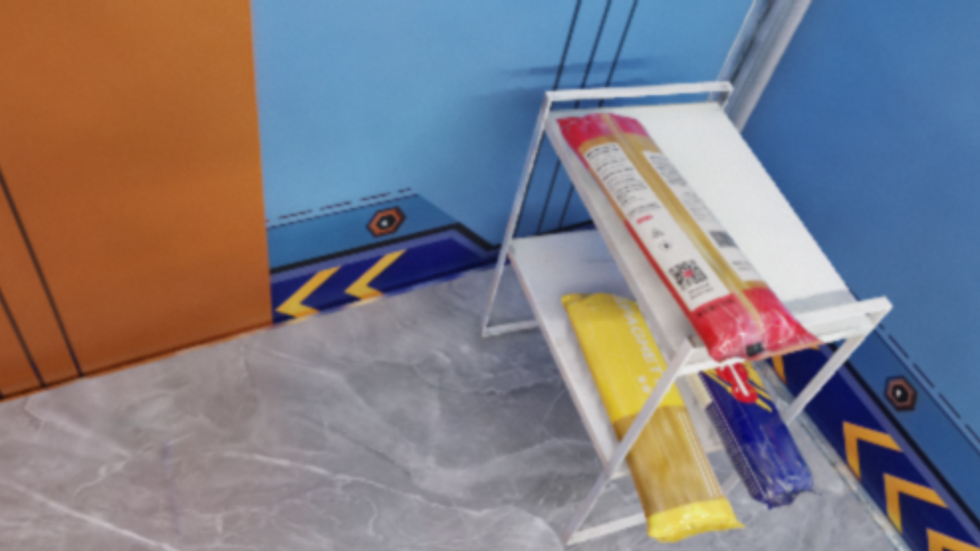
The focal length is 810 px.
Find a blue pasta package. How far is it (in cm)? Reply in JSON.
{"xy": [760, 450], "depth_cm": 75.3}
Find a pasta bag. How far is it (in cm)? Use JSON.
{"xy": [643, 175], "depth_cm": 67.1}
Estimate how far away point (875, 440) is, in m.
1.034
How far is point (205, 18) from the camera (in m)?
0.624
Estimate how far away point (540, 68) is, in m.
0.855
